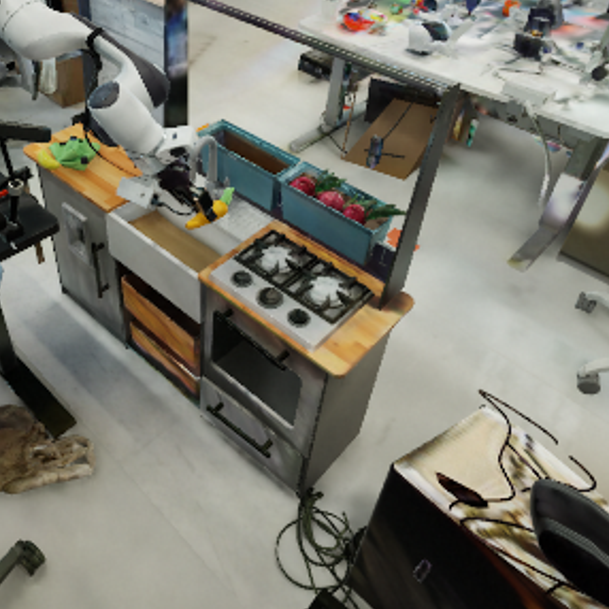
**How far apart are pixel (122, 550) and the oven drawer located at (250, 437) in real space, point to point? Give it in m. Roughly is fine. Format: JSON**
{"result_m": 0.4}

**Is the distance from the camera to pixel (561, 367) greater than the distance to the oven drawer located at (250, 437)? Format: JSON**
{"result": true}

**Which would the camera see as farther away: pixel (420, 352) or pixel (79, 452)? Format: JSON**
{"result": "pixel (420, 352)"}

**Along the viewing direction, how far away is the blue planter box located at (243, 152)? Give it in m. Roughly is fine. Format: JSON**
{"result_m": 1.5}

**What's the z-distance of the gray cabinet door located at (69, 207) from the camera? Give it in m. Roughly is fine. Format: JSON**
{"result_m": 1.6}

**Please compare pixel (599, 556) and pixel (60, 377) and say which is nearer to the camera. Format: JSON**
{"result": "pixel (599, 556)"}

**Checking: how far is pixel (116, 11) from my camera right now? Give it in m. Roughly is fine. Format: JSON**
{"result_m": 1.4}

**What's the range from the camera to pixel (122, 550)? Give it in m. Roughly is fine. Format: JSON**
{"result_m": 1.5}

